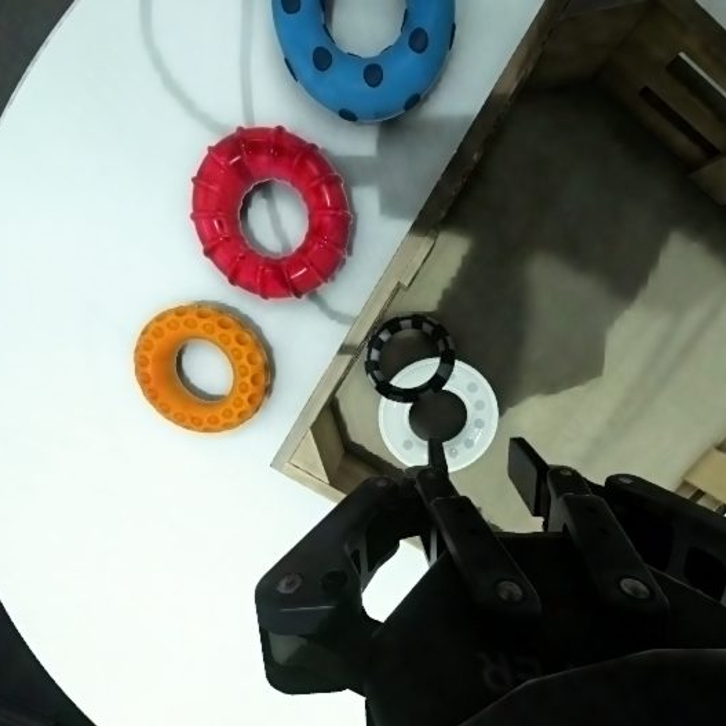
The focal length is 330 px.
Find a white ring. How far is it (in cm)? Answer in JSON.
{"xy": [470, 437], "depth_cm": 22.6}
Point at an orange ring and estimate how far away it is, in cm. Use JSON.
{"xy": [183, 409], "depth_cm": 22.2}
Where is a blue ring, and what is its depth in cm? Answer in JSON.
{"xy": [364, 86], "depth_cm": 17.3}
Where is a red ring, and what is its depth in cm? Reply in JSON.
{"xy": [327, 232], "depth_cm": 19.0}
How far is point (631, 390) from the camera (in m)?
0.239
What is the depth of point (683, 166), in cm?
20.3
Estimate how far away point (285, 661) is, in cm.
7.3
